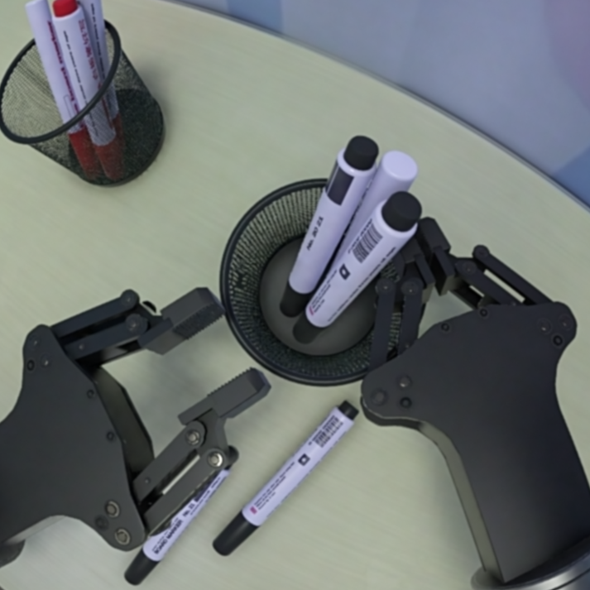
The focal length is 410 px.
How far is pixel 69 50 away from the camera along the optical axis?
0.562 ft

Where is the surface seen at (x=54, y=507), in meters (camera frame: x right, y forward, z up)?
(-0.088, 0.117, -0.076)

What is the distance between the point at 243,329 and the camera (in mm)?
186

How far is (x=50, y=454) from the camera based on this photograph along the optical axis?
123mm

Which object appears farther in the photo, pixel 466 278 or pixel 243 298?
pixel 243 298

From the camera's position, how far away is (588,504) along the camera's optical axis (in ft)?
0.339

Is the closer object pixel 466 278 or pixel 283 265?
pixel 466 278

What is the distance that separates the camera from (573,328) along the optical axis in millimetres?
132

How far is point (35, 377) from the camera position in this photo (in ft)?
0.432

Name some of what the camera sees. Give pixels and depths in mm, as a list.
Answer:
- black mesh pen holder [153, 151]: 287 mm
- white marker [263, 498]: 251 mm

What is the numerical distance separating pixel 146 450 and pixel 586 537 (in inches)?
6.40

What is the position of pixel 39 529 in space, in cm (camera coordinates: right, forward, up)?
(-11.0, 13.1, -9.9)

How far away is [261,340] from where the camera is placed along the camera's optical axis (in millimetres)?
211

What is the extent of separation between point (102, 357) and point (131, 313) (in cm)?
2.3

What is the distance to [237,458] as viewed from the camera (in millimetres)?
136

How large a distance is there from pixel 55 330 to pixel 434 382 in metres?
0.141

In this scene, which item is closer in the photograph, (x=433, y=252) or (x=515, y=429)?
(x=515, y=429)
